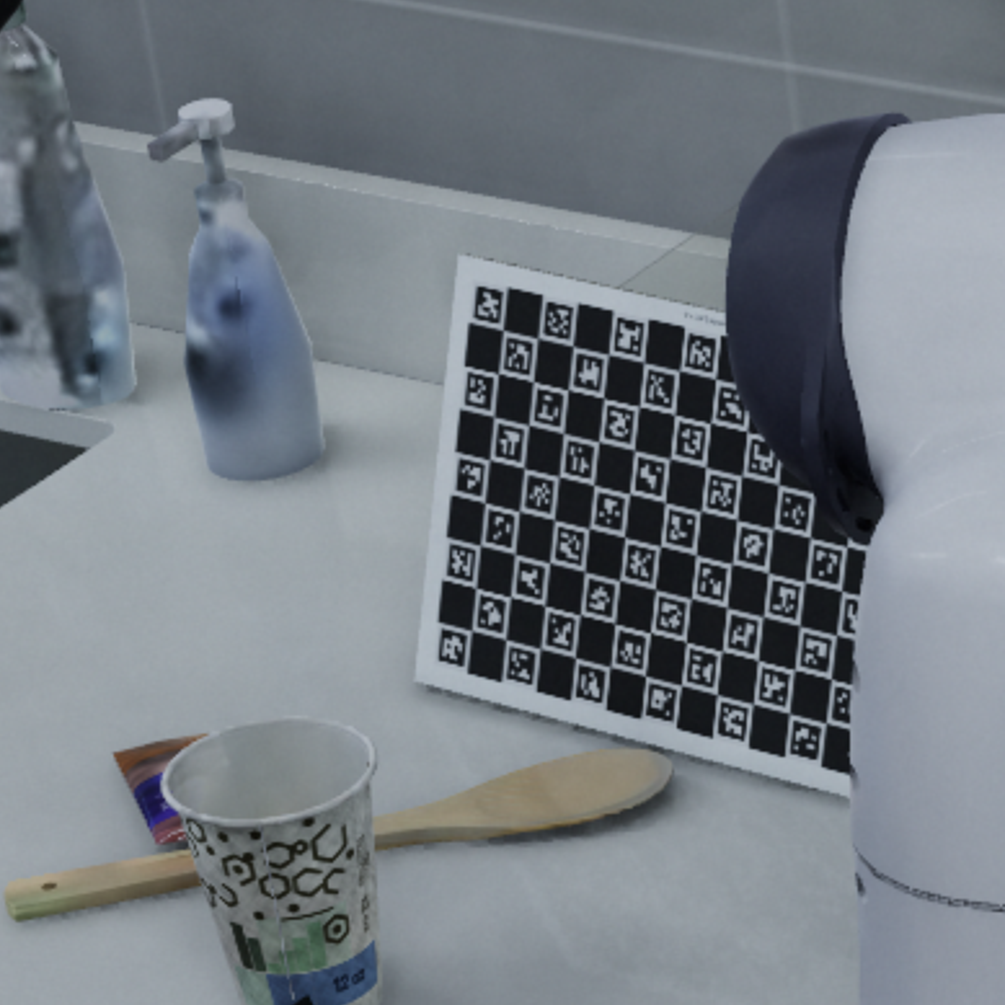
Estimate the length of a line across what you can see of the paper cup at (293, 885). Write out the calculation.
Actual span: about 7.2 cm
Edge pixels: (212, 916), (374, 856)
Apparent span = sqrt((374 - 212)^2 + (916 - 856)^2) = 173 px
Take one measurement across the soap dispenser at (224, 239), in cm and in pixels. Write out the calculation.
Actual span: about 19.5 cm
Edge pixels: (197, 101), (273, 480)
Apparent span = sqrt((273 - 197)^2 + (480 - 101)^2) = 387 px
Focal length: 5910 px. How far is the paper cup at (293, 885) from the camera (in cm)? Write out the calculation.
Distance from the camera = focal length * actual span / apparent span = 5910 * 7.2 / 173 = 246.0 cm
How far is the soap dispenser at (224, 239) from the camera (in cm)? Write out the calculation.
Distance from the camera = focal length * actual span / apparent span = 5910 * 19.5 / 387 = 297.8 cm
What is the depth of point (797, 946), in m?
2.547
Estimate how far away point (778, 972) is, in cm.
252.9
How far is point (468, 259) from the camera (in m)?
2.719
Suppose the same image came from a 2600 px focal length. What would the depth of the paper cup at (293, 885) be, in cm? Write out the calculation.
Distance from the camera = focal length * actual span / apparent span = 2600 * 7.2 / 173 = 108.2 cm
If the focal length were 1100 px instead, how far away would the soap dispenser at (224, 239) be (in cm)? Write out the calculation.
Distance from the camera = focal length * actual span / apparent span = 1100 * 19.5 / 387 = 55.4 cm
